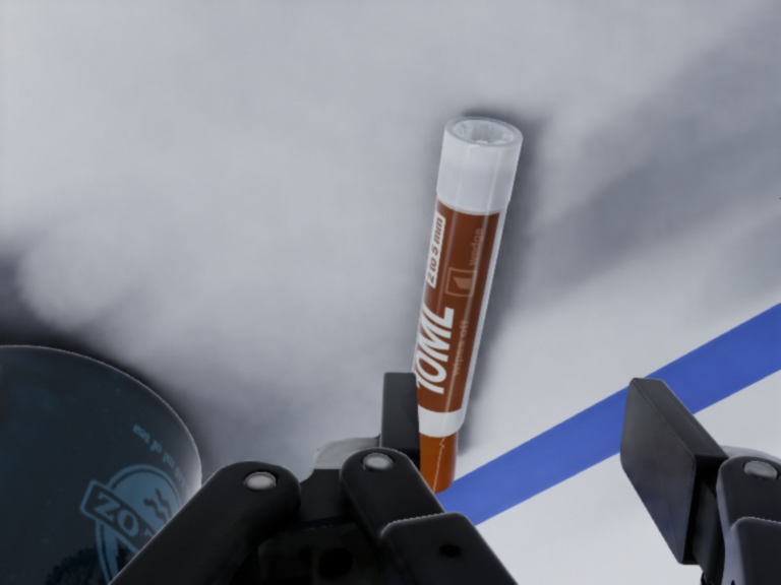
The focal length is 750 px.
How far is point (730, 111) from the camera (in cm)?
17.9
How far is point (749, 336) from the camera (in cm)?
21.8
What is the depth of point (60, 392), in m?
0.204
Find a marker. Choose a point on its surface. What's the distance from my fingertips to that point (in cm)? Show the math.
Where the fingertips would meet: pixel (517, 410), depth ≈ 16.9 cm
Marker: pixel (442, 391), depth ≈ 20.6 cm
Forward = object depth - fingertip depth = 20.6 - 16.9 = 3.7 cm
Right of the fingertips ≈ -1.4 cm
Down from the fingertips ≈ 0.1 cm
Total distance = √(forward² + right² + down²) = √(3.7² + (-1.4)² + 0.1²) = 4.0 cm
